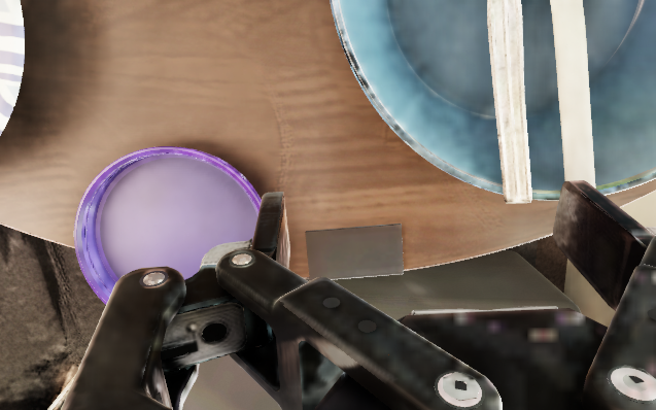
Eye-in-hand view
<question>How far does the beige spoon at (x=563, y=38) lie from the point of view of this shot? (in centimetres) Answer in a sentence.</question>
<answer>The beige spoon at (x=563, y=38) is at a depth of 19.5 cm.</answer>
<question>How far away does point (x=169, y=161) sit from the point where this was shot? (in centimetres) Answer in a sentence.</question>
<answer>The camera is separated from point (x=169, y=161) by 24.3 cm.</answer>
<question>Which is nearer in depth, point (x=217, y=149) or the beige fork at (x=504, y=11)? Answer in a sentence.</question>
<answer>In this photo, of point (x=217, y=149) and the beige fork at (x=504, y=11), the one closer to the camera is the beige fork at (x=504, y=11).</answer>
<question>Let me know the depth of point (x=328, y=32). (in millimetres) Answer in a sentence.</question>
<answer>Seen from the camera, point (x=328, y=32) lies at a depth of 233 mm.</answer>
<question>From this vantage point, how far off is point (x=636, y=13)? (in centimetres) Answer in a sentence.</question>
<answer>Point (x=636, y=13) has a depth from the camera of 22.9 cm.</answer>
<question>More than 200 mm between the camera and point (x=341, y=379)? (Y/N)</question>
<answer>N</answer>
